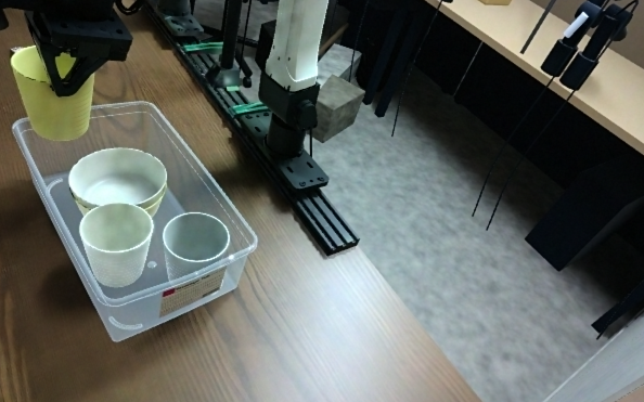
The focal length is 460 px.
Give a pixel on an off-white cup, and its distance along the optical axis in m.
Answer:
(126,227), 0.578 m

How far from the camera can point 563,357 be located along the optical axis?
65.14 inches

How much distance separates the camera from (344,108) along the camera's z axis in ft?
7.054

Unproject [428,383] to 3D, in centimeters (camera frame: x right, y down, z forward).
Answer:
(13.8, 23.5, 59.5)

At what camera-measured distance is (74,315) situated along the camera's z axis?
1.758 ft

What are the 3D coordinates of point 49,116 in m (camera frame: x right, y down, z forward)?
(-0.289, -0.090, 0.492)

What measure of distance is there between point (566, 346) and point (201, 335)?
5.228ft

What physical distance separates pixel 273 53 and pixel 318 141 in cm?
155.0

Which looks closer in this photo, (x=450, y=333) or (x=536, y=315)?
(x=450, y=333)

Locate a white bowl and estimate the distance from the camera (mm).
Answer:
(102, 170), 657 mm

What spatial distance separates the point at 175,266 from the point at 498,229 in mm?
1830

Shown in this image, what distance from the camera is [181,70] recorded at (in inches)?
37.63

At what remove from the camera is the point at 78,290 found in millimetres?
559

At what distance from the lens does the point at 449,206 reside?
210.8cm

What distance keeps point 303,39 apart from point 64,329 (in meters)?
0.454

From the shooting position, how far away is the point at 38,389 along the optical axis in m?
0.473

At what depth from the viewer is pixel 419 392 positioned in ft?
1.909

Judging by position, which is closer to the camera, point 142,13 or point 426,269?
point 142,13

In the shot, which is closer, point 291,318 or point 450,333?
point 291,318
